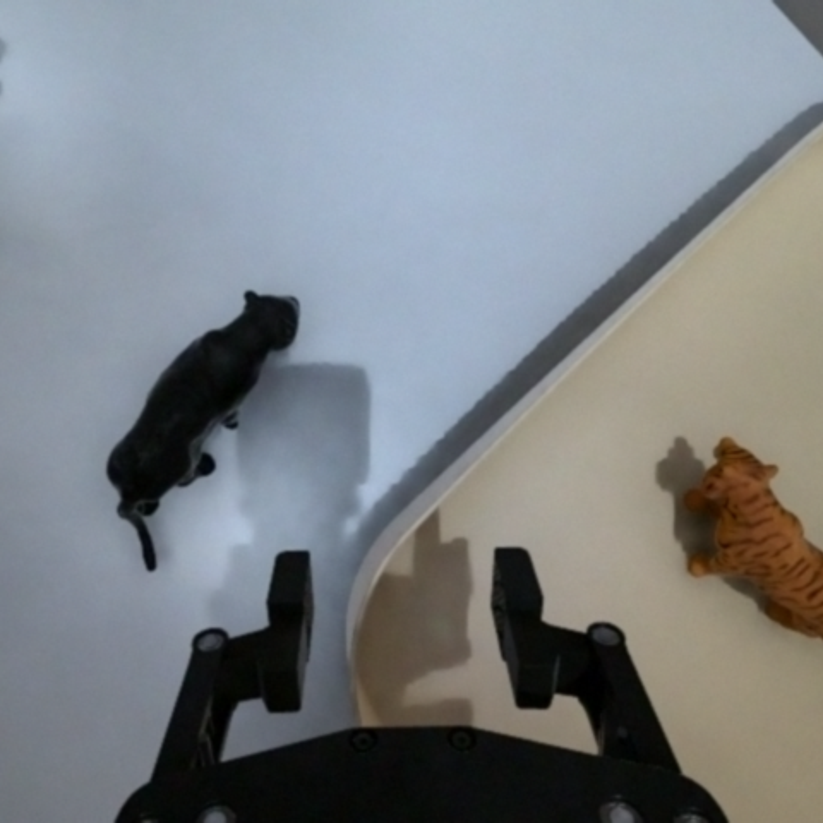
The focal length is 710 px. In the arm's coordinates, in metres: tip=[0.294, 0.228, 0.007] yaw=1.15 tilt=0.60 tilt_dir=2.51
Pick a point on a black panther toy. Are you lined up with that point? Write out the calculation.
Black panther toy: at (179, 412)
Going straight down, the gripper lands at: (375, 570)
Offset right in the picture ~ -0.059 m
Offset up in the picture ~ 0.049 m
Picture right, in the arm's axes = (cos(yaw), sin(yaw)) = (cos(1.15), sin(1.15)) = (0.408, 0.913)
Picture up, in the arm's axes = (-sin(yaw), cos(yaw)) = (-0.913, 0.408)
Move = offset right * picture right + offset up * picture up = -0.059 * (0.408, 0.913) + 0.049 * (-0.913, 0.408) = (-0.069, -0.034) m
Goal = tip + move = (0.294, 0.228) + (-0.069, -0.034) = (0.225, 0.194) m
Length of the move = sqrt((-0.069)**2 + (-0.034)**2) = 0.077 m
Lined up (within 0.02 m)? 0.077 >= 0.02, so no
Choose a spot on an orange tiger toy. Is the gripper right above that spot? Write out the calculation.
Orange tiger toy: at (768, 540)
Going straight down, the gripper lands at: (375, 570)
Offset right in the picture ~ 0.134 m
Offset up in the picture ~ 0.004 m
Picture right, in the arm's axes = (cos(yaw), sin(yaw)) = (cos(1.15), sin(1.15)) = (0.408, 0.913)
Picture up, in the arm's axes = (-sin(yaw), cos(yaw)) = (-0.913, 0.408)
Move = offset right * picture right + offset up * picture up = 0.134 * (0.408, 0.913) + 0.004 * (-0.913, 0.408) = (0.051, 0.124) m
Goal = tip + move = (0.294, 0.228) + (0.051, 0.124) = (0.345, 0.352) m
Length of the move = sqrt(0.051**2 + 0.124**2) = 0.134 m
Lined up (within 0.02 m)? 0.134 >= 0.02, so no
